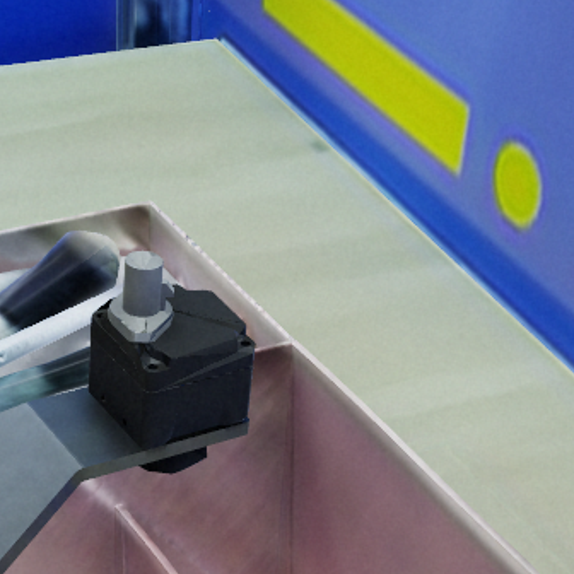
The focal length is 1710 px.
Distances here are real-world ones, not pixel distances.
Q1. Give an estimate of the distance between pixel (x=209, y=322) and pixel (x=185, y=402).
A1. 1.8 centimeters

Q2. What's the camera's distance to pixel (x=69, y=344)?
A2. 54.3 centimeters

Q3. How much is the distance from pixel (x=69, y=344) to pixel (x=154, y=504)?
A3. 6.1 centimeters

Q4. What distance separates pixel (x=185, y=402) from the camera?
A4. 33.5 centimeters

Q5. Say the depth of pixel (x=154, y=504).
A5. 51.9 centimeters

Q6. Pixel (x=185, y=544) is it farther from camera than pixel (x=209, y=322)? True or false?
A6. True

Q7. Could you estimate how far pixel (x=127, y=291) is from the camera?
A7. 33.3 centimeters

